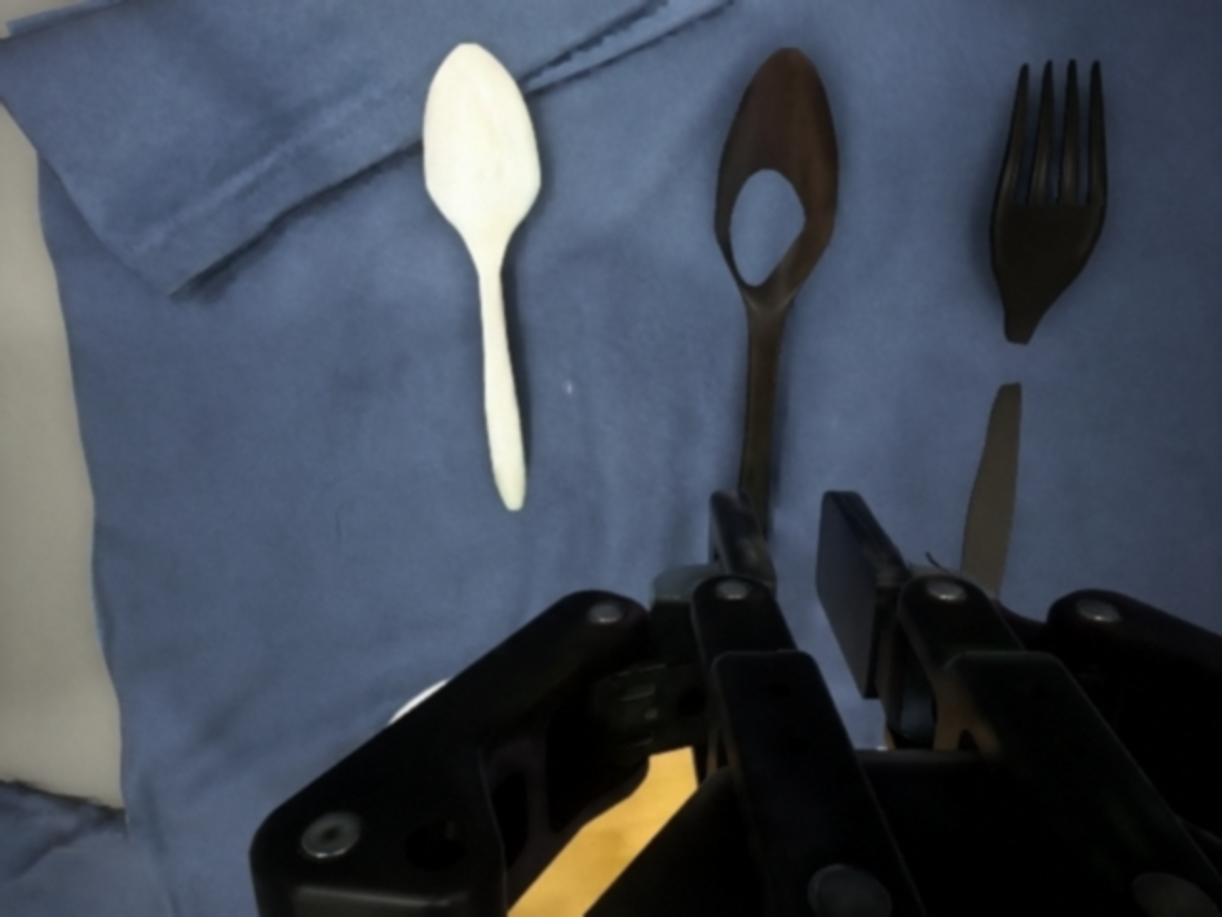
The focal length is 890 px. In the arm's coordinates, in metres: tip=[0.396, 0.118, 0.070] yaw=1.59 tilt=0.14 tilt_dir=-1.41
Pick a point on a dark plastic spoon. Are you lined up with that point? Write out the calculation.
Dark plastic spoon: pixel (797, 127)
Where the gripper would land: (770, 388)
Offset right in the picture ≈ 0.002 m
Offset up in the picture ≈ 0.073 m
Picture right, in the arm's axes = (cos(yaw), sin(yaw)) = (cos(1.59), sin(1.59)) = (-0.019, 1.000)
Picture up, in the arm's axes = (-sin(yaw), cos(yaw)) = (-1.000, -0.019)
Move = offset right × picture right + offset up × picture up = 0.002 × (-0.019, 1.000) + 0.073 × (-1.000, -0.019) = (-0.073, 0.001) m
New position = tip + move = (0.396, 0.118) + (-0.073, 0.001) = (0.323, 0.119) m
Length of the move = √((-0.073)² + 0.001²) = 0.073 m
Lined up (within 0.02 m)? 0.073 ≥ 0.02, so no
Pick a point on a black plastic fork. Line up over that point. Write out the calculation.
Black plastic fork: pixel (1039, 253)
Where the gripper would land: (770, 388)
Offset right in the picture ≈ 0.068 m
Offset up in the picture ≈ 0.042 m
Picture right, in the arm's axes = (cos(yaw), sin(yaw)) = (cos(1.59), sin(1.59)) = (-0.019, 1.000)
Picture up, in the arm's axes = (-sin(yaw), cos(yaw)) = (-1.000, -0.019)
Move = offset right × picture right + offset up × picture up = 0.068 × (-0.019, 1.000) + 0.042 × (-1.000, -0.019) = (-0.043, 0.067) m
New position = tip + move = (0.396, 0.118) + (-0.043, 0.067) = (0.353, 0.185) m
Length of the move = √((-0.043)² + 0.067²) = 0.080 m
Lined up before the move (within 0.02 m)? 0.080 ≥ 0.02, so no
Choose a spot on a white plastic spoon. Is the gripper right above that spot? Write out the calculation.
White plastic spoon: pixel (478, 115)
Where the gripper would land: (770, 388)
Offset right in the picture ≈ -0.083 m
Offset up in the picture ≈ 0.076 m
Picture right, in the arm's axes = (cos(yaw), sin(yaw)) = (cos(1.59), sin(1.59)) = (-0.019, 1.000)
Picture up, in the arm's axes = (-sin(yaw), cos(yaw)) = (-1.000, -0.019)
Move = offset right × picture right + offset up × picture up = -0.083 × (-0.019, 1.000) + 0.076 × (-1.000, -0.019) = (-0.074, -0.084) m
New position = tip + move = (0.396, 0.118) + (-0.074, -0.084) = (0.322, 0.034) m
Length of the move = √((-0.074)² + (-0.084)²) = 0.112 m
Lined up (within 0.02 m)? 0.112 ≥ 0.02, so no
